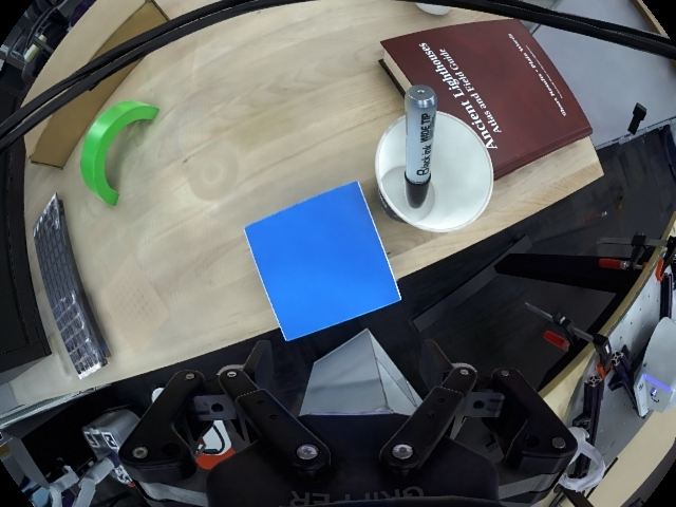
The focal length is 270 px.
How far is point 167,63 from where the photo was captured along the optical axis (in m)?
0.284

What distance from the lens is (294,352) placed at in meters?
1.177

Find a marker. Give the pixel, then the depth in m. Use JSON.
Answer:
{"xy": [415, 163], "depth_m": 0.194}

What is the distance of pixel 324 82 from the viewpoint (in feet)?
0.914

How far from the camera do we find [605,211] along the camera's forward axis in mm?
1100

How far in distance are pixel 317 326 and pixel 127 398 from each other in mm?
1931

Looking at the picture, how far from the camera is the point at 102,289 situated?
0.970ft

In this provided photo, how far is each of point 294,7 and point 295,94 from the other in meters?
0.167

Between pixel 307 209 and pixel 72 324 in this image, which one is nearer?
pixel 307 209

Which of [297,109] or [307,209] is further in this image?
[297,109]

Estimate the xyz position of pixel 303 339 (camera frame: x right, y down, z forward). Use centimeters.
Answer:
(-15.4, 38.6, 117.4)

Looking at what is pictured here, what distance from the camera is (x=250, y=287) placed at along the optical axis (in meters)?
0.287

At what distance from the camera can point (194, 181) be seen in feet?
0.940

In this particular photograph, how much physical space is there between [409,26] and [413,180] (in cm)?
25.6

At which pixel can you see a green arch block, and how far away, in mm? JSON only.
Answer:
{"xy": [96, 144], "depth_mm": 217}

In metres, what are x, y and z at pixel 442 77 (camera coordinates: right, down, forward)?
(0.112, -0.190, 0.237)

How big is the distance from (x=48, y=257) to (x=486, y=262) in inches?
57.83

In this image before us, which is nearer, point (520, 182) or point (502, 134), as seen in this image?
point (502, 134)

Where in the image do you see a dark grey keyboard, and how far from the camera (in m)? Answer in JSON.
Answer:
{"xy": [78, 345], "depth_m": 0.280}

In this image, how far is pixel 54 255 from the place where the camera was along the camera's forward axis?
0.277 m
